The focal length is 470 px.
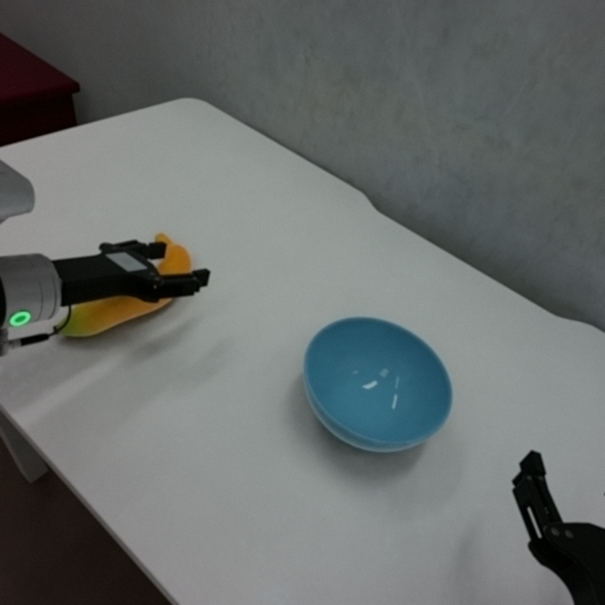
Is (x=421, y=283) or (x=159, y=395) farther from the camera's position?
(x=421, y=283)

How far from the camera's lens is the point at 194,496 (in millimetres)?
410

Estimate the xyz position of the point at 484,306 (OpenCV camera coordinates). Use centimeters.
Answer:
(25.1, 0.6, 65.6)

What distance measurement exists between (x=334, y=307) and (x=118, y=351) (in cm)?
26.0

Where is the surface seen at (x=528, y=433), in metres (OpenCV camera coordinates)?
(0.248, 0.144, 0.521)

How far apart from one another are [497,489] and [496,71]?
501 millimetres

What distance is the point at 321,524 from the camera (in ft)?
1.356

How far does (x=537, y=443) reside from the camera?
0.513m

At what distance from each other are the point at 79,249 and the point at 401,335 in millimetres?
406

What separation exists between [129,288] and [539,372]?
1.601ft

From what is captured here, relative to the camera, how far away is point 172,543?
0.382 meters

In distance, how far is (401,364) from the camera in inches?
20.27

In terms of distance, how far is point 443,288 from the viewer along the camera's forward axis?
2.192 feet

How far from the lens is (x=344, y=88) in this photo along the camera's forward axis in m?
0.747

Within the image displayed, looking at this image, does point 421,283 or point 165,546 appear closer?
point 165,546

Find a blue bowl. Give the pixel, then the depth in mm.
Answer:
[365,382], 518 mm

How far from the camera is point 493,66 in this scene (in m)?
0.602

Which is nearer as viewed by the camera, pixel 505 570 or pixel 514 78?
pixel 505 570
